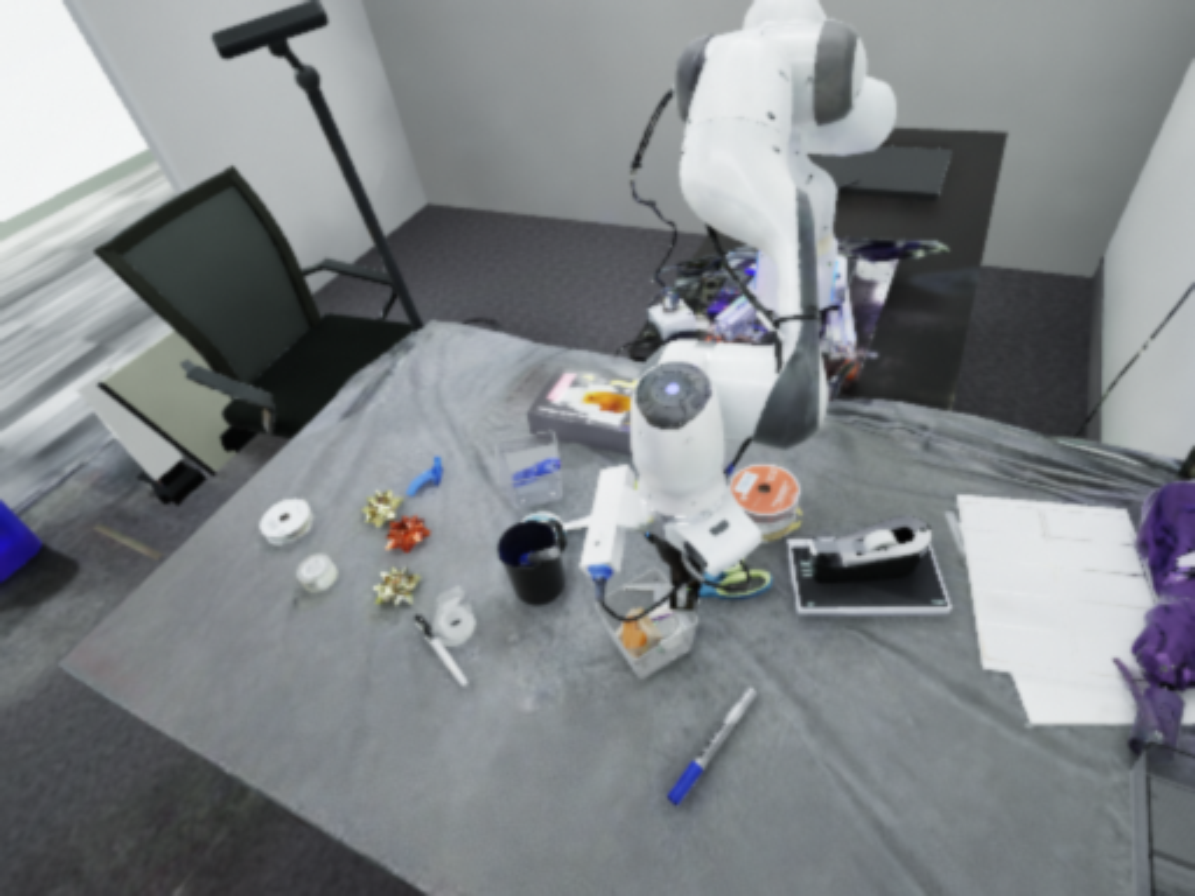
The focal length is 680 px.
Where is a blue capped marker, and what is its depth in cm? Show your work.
Location: (741, 708)
Endpoints: (698, 765), (752, 688)
Span in the image = √((752 − 698)² + (765 − 688)²) = 94 px
Actual span ≈ 11.5 cm
Depth = focal length × actual span ÷ span in the image = 680 × 11.5 ÷ 94 = 83.2 cm
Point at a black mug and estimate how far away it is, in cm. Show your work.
Location: (537, 584)
Endpoints: (532, 520), (532, 606)
Span in the image = 606 − 520 = 86 px
Actual span ≈ 12.0 cm
Depth = focal length × actual span ÷ span in the image = 680 × 12.0 ÷ 86 = 94.9 cm
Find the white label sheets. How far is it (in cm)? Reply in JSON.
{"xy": [1065, 598], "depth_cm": 87.7}
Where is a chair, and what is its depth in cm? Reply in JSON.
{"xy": [264, 339], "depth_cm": 198.2}
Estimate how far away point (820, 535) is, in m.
1.003
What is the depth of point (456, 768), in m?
0.833
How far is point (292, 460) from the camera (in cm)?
127.9
